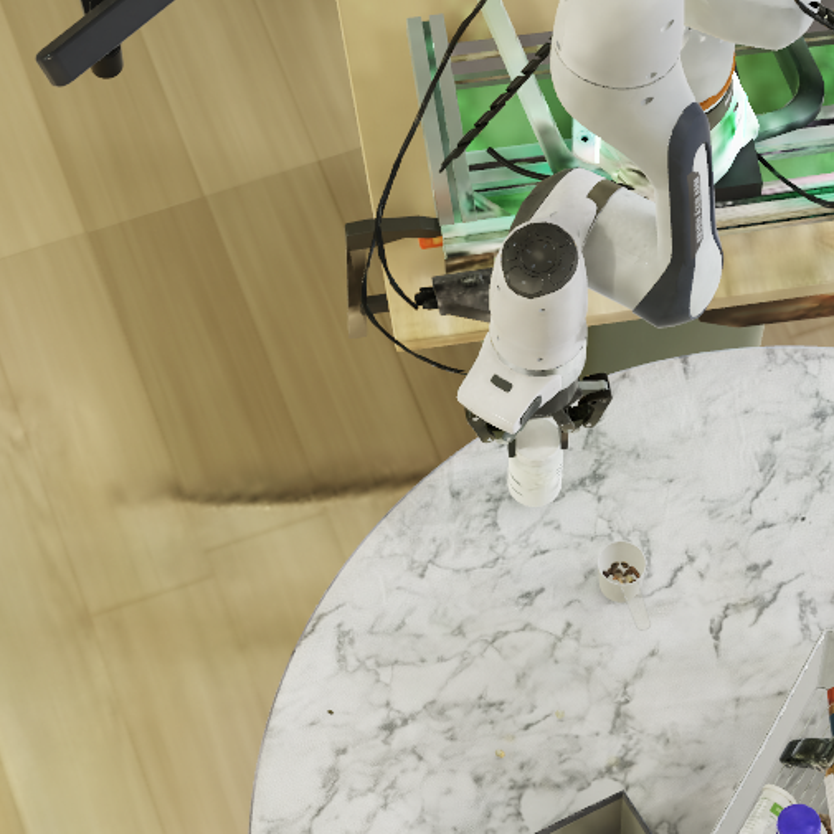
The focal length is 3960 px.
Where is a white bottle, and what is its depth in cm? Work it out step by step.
Pixel: (544, 478)
Opposite edges: (509, 478), (561, 478)
Span in the image = 561 - 509 = 52 px
True span: about 5.1 cm
Depth = focal length * true span / span in the image = 3960 * 5.1 / 52 = 388.4 cm
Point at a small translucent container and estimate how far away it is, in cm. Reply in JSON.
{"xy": [618, 552], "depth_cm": 382.7}
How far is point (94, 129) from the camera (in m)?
4.952
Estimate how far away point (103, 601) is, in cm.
462.7
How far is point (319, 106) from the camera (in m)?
4.963
